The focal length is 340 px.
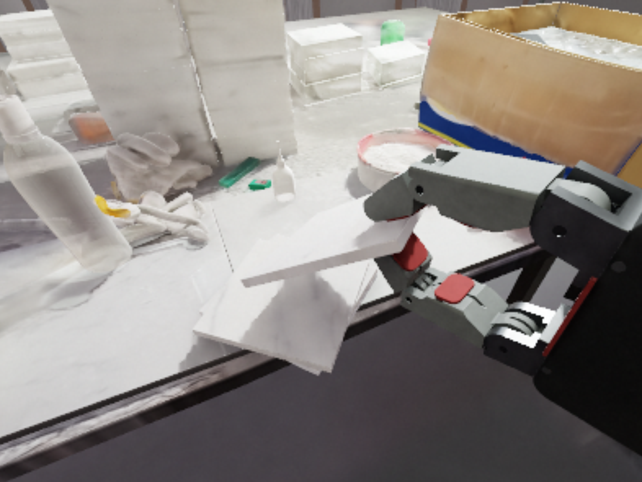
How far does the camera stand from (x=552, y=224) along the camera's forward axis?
157mm

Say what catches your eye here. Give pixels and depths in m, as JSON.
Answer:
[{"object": "translucent plastic bottle", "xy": [82, 223], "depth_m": 0.409}, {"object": "white tile", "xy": [348, 227], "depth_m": 0.286}]

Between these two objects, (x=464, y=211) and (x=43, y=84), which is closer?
(x=464, y=211)

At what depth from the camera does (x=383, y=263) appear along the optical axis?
27.3 cm

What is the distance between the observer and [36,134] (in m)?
0.37

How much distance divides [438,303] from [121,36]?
1.932 ft

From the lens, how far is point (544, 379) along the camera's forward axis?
200mm

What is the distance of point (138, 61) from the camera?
0.57 metres

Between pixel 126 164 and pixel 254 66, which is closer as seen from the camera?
pixel 126 164

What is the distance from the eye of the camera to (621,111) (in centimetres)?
42.1

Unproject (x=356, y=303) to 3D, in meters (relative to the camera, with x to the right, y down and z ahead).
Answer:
(0.042, 0.076, 0.373)

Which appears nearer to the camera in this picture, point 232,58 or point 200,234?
point 200,234

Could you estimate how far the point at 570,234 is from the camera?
152 millimetres

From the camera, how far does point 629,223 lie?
5.46 inches

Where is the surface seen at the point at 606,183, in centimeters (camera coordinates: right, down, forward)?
(13.6, -2.5, 15.8)

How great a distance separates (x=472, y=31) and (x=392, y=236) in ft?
1.68

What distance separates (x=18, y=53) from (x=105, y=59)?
2.163 feet

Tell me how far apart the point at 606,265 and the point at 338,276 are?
0.27 metres
